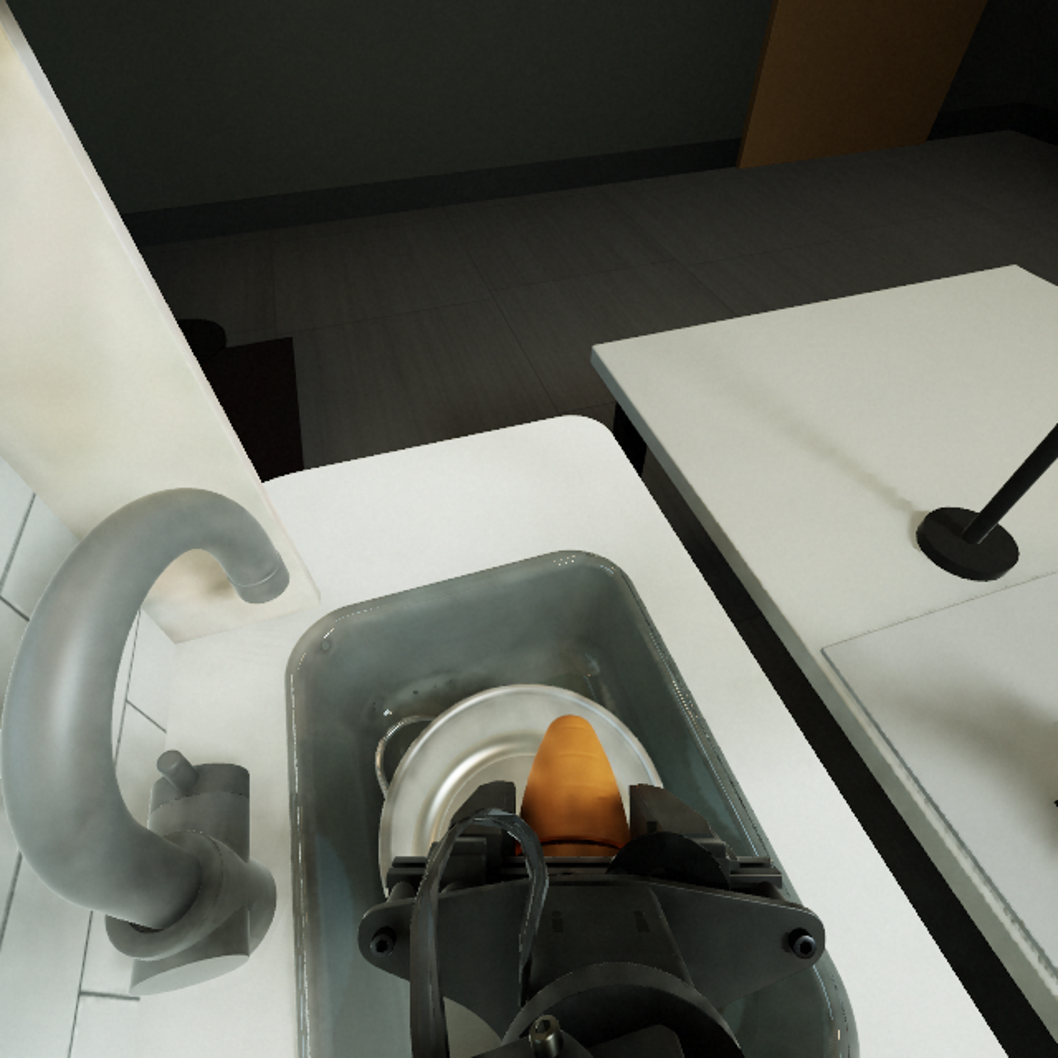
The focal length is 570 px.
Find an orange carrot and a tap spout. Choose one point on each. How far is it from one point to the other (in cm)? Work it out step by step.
Orange carrot: at (556, 794), depth ≈ 17.5 cm
Tap spout: at (71, 786), depth ≈ 13.0 cm
Gap in the image plane ≈ 11.5 cm
Depth gap = 17.5 - 13.0 = 4.5 cm
Total distance = √(gap in the image plane² + depth gap²) = √(11.5² + 4.5²) = 12.3 cm
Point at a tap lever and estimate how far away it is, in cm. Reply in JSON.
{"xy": [176, 786], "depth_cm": 19.9}
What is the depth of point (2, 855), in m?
0.157
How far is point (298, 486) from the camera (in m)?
0.359
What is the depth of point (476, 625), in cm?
31.5
